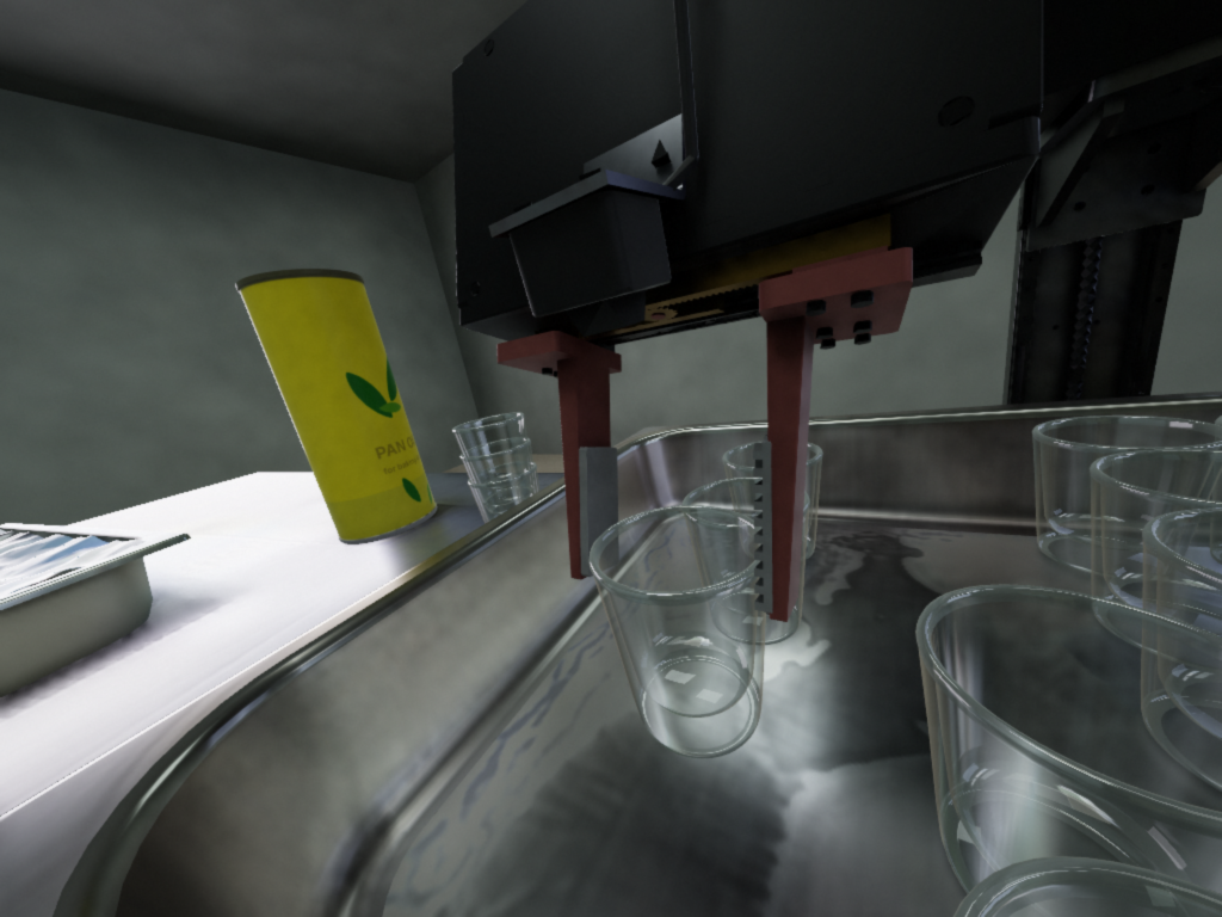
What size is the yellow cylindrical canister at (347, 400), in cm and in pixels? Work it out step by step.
Actual span ≈ 24.1 cm
Edge pixels: (293, 268), (401, 532)
Apparent span = √((401 - 293)² + (532 - 268)²) = 285 px
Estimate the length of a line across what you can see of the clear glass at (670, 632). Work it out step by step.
Actual span ≈ 4.1 cm
Edge pixels: (613, 636), (764, 627)
Apparent span = √((764 - 613)² + (636 - 627)²) = 151 px
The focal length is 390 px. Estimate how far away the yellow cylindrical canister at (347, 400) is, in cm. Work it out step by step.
Depth = focal length × actual span / apparent span = 390 × 24.1 / 285 = 33.0 cm
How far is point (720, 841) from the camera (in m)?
0.106
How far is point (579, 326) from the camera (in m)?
0.082
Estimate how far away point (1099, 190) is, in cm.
48.4
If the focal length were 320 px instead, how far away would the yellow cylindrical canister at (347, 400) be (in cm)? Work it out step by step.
Depth = focal length × actual span / apparent span = 320 × 24.1 / 285 = 27.1 cm
